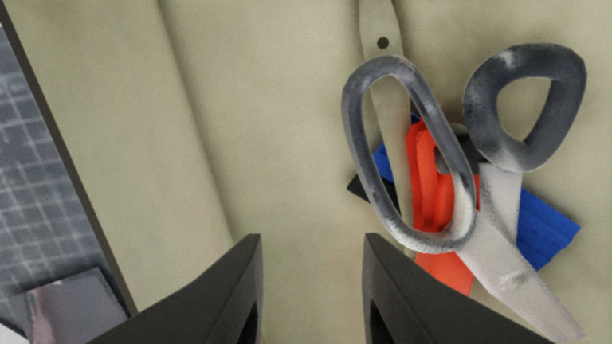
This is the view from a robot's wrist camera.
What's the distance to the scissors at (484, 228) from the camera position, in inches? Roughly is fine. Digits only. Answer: 8
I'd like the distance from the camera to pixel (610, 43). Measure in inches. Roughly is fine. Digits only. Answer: 8
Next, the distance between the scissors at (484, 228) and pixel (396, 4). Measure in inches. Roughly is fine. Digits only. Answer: 4
